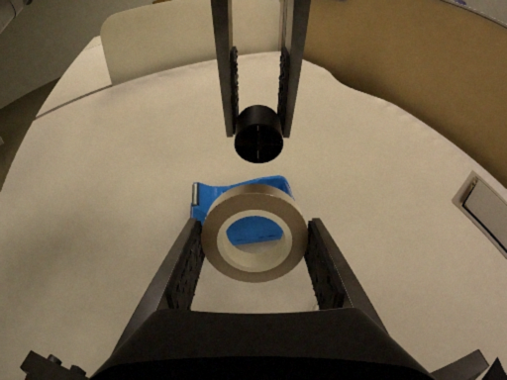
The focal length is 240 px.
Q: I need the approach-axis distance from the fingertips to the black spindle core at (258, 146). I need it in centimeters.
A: roughly 2.3 cm
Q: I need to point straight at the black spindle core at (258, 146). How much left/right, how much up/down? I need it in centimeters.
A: 0.2 cm to the right, then 4.2 cm up
